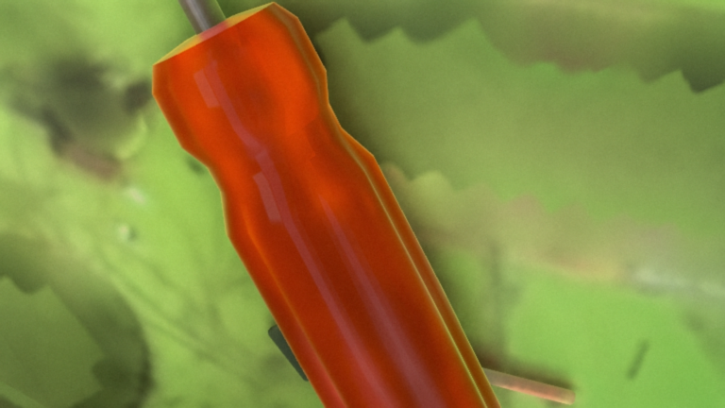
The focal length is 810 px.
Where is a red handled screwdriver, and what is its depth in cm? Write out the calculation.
Pixel: (336, 216)
Opposite edges: (239, 256), (385, 179)
Size in pixels = sqrt((385 - 239)**2 + (256 - 179)**2) = 165 px
Actual size ~ 3.1 cm
Depth = focal length * actual size / size in pixels = 810 * 3.1 / 165 = 15.2 cm
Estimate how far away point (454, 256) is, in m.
0.174
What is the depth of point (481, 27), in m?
0.156
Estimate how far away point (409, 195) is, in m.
0.170
